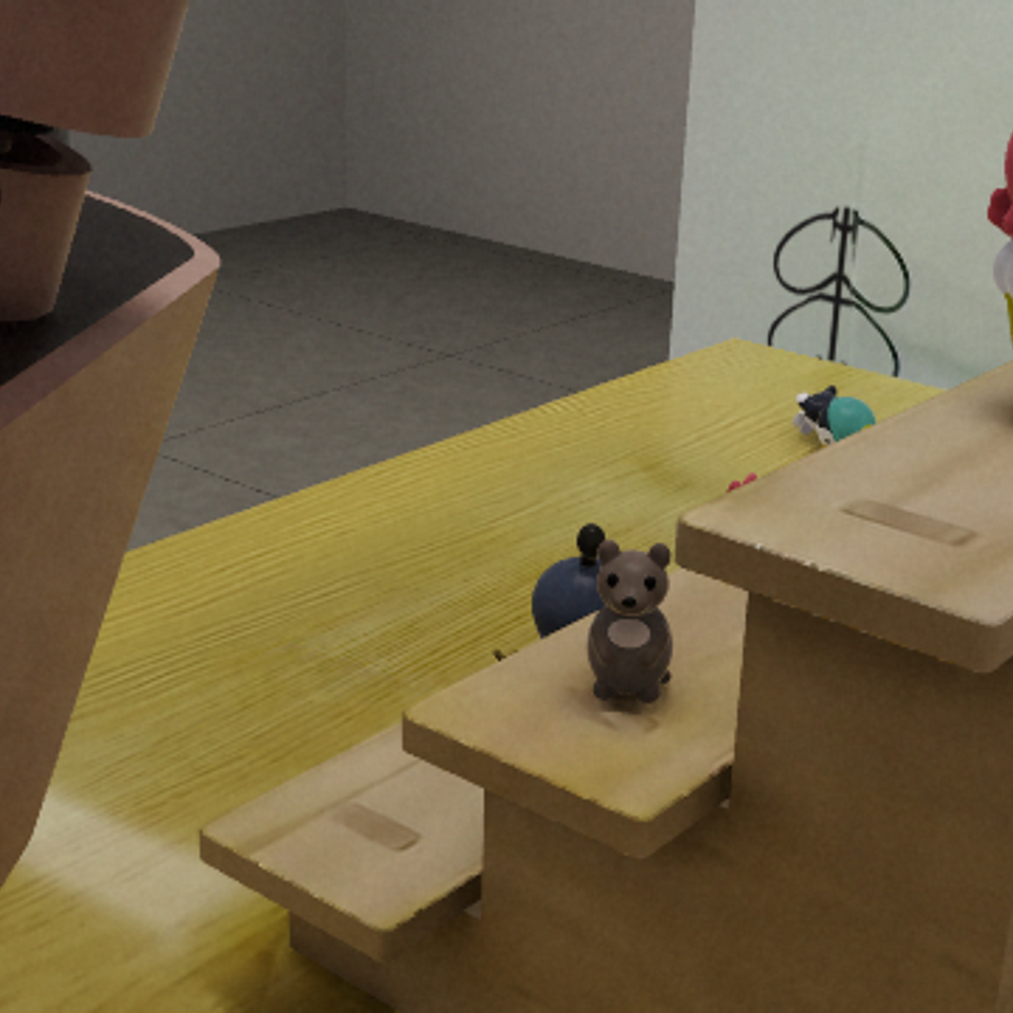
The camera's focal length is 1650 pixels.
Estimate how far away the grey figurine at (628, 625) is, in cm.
35.0
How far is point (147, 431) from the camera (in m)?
0.215
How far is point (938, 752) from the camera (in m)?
0.294
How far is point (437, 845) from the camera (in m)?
0.395
